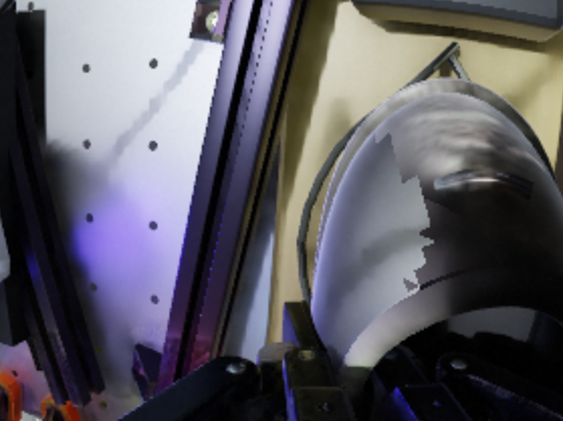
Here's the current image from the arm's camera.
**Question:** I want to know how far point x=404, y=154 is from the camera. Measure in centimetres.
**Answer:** 12.2

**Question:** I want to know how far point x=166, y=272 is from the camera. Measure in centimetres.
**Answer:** 24.9

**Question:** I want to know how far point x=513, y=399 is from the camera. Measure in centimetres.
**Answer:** 10.6

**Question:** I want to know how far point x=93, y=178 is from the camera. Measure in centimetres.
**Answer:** 25.1

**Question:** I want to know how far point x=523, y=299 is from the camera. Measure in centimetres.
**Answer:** 8.1

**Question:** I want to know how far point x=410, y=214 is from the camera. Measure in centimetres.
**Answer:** 10.8

